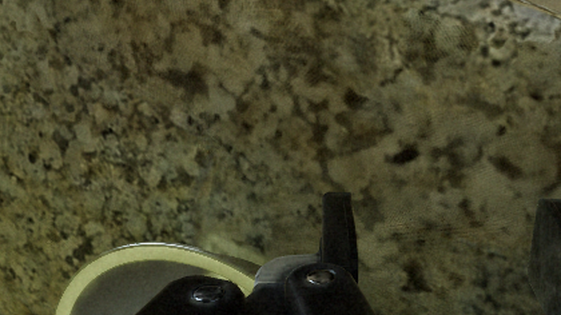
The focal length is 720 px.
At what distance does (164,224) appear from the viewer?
34.3cm

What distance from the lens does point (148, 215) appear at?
345 millimetres

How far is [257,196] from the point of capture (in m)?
0.316

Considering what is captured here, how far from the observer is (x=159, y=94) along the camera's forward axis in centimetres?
31.8

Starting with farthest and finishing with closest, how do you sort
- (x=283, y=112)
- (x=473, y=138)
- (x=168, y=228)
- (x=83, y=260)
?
(x=83, y=260) > (x=168, y=228) > (x=283, y=112) > (x=473, y=138)

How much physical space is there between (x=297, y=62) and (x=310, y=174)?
4.8cm

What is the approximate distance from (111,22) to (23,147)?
0.290 feet

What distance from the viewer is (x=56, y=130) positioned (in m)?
0.350

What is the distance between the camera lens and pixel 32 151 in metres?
0.361

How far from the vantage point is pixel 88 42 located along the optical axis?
323 mm

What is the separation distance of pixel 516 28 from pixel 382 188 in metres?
0.084

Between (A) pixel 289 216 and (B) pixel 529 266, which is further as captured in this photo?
(A) pixel 289 216

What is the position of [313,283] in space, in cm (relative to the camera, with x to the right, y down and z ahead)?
(0.6, 2.1, 12.1)

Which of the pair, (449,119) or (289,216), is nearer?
(449,119)

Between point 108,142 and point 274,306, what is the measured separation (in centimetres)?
22.9

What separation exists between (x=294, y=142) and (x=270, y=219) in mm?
40

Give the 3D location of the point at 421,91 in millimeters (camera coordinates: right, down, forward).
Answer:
(53, -25, 266)

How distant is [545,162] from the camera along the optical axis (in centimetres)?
25.6

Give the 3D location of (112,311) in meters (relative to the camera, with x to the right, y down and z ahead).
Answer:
(-0.074, 0.069, 0.337)

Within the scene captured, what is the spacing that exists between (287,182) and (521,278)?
0.102 m

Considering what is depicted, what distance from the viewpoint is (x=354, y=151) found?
0.943 feet

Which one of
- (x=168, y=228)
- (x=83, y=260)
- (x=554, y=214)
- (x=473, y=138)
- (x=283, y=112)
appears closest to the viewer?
(x=554, y=214)

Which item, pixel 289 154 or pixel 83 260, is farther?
pixel 83 260
